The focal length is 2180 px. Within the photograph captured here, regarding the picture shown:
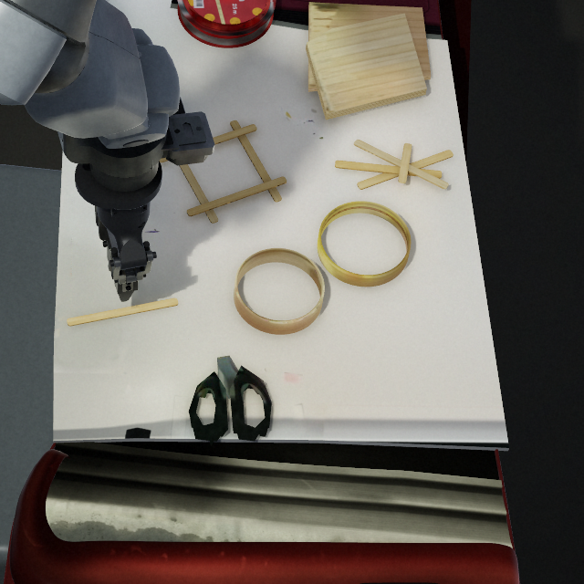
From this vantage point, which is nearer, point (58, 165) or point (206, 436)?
point (206, 436)

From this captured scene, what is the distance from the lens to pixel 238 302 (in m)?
2.167

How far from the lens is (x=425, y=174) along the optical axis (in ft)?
7.491

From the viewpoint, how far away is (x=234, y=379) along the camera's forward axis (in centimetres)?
213.3

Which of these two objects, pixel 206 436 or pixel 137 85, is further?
pixel 206 436

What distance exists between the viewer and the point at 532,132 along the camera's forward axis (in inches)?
127.34

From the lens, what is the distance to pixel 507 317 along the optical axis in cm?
304.9

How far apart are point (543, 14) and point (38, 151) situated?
0.818 metres

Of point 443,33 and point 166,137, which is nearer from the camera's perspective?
point 166,137

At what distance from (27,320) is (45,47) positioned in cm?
120.8

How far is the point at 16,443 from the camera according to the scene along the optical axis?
2.585 m

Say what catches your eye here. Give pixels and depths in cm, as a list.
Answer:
- beige tape roll (244, 309): 216.2 cm
- black scissors (224, 385): 212.8 cm
- tan popsicle stick (380, 169): 228.8 cm
- wooden panel (389, 70): 234.5 cm
- yellow tape roll (338, 270): 220.0 cm

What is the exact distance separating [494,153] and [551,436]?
1.573ft

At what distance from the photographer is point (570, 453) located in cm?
293.5

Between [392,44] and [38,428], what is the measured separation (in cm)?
64.1

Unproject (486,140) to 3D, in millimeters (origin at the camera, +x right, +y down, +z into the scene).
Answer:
(288, -225, 3220)

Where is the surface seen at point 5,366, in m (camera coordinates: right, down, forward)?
(-0.347, 0.090, 2.642)

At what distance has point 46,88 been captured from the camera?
160.5 cm
